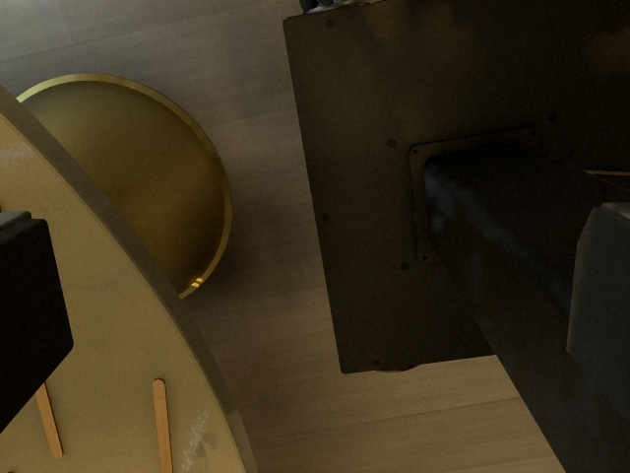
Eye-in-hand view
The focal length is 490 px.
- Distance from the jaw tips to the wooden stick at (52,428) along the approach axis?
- 12.0 centimeters
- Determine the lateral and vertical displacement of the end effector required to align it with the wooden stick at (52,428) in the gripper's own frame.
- 12.9 centimeters to the left; 13.7 centimeters down
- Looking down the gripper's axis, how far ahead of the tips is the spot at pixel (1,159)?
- 12.2 centimeters
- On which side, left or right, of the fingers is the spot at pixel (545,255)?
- Right
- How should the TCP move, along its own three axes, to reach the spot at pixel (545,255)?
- 15.4 centimeters to the right; 9.4 centimeters down; 24.0 centimeters forward
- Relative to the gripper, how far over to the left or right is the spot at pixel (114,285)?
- 8.9 centimeters to the left
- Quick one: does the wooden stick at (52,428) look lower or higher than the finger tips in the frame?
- Lower
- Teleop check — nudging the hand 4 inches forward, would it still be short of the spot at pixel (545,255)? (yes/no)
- Yes
